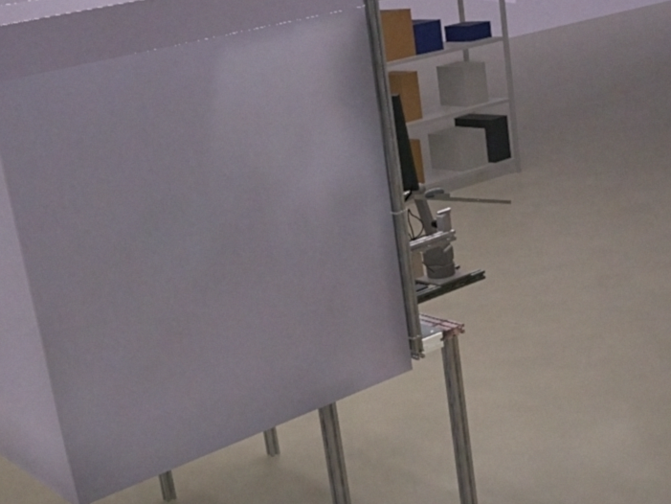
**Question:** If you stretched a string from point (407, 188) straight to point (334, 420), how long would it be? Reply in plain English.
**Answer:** A string stretched from point (407, 188) to point (334, 420) would measure 0.69 metres.

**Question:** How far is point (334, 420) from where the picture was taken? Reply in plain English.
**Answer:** Point (334, 420) sits 3.52 metres from the camera.

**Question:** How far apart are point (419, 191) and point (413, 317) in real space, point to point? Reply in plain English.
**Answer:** The segment joining point (419, 191) and point (413, 317) has a length of 0.62 metres.

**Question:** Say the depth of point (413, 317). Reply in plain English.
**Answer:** The z-distance from the camera to point (413, 317) is 3.57 metres.

